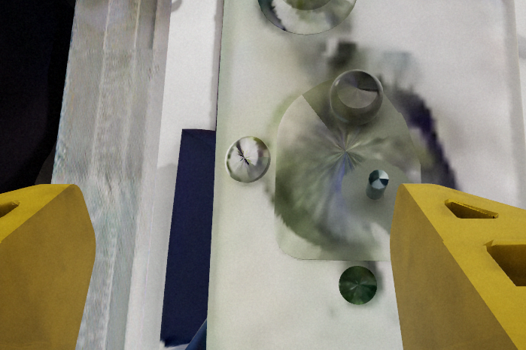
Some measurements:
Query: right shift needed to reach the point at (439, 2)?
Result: Yes
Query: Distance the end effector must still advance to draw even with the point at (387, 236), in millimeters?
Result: For the fingertips to be even with the point at (387, 236), the arm must advance 54 millimeters.
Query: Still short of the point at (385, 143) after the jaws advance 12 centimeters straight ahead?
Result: No
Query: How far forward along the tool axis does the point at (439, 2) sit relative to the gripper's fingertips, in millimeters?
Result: To be level with the point at (439, 2), the gripper must still advance 117 millimeters.
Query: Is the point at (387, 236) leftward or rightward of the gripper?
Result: To bring the tool in line with the point at (387, 236), nudge it right.
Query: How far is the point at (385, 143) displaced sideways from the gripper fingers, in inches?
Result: The arm's lateral step to align the jaws with the point at (385, 143) is 1.5 inches right.
